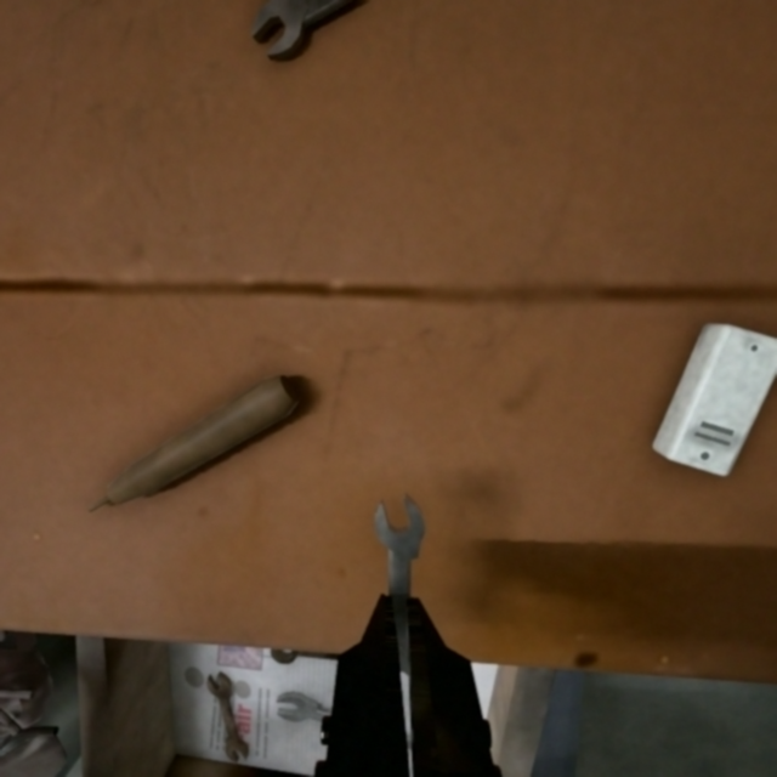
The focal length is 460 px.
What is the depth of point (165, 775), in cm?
36.0
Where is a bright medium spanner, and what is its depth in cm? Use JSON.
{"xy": [312, 713], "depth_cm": 35.0}
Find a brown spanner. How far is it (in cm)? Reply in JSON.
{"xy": [233, 737], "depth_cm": 36.3}
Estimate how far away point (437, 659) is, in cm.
10.5
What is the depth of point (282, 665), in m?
0.348
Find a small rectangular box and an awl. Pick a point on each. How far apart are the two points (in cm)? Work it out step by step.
Small rectangular box: at (704, 427), depth ≈ 15.3 cm
Awl: at (227, 421), depth ≈ 16.3 cm
Difference across the image ≈ 16.2 cm
Depth difference = 16.3 - 15.3 = 1.0 cm
Total distance = √(difference across the image² + depth difference²) = √(16.2² + 1.0²) = 16.2 cm
